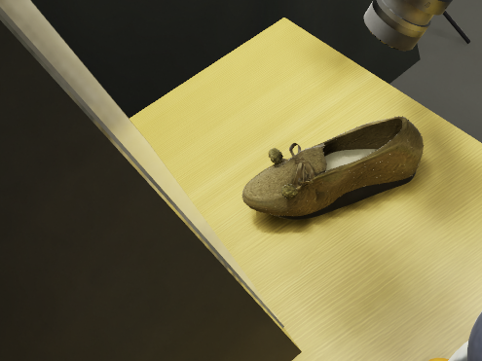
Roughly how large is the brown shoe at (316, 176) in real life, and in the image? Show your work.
Physical size ≈ 23.9 cm
Endpoints: (241, 197), (423, 147)
Size in the image = √((423 - 241)² + (197 - 147)²) = 189 px
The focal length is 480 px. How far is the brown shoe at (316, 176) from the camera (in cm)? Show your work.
Distance = focal length · physical size / size in the image = 480 · 23.9 / 189 = 60.7 cm
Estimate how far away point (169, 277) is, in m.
0.283
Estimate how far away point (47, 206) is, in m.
0.221
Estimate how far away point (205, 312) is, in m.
0.316
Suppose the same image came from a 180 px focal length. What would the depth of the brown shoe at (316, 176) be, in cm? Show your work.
Distance = focal length · physical size / size in the image = 180 · 23.9 / 189 = 22.8 cm
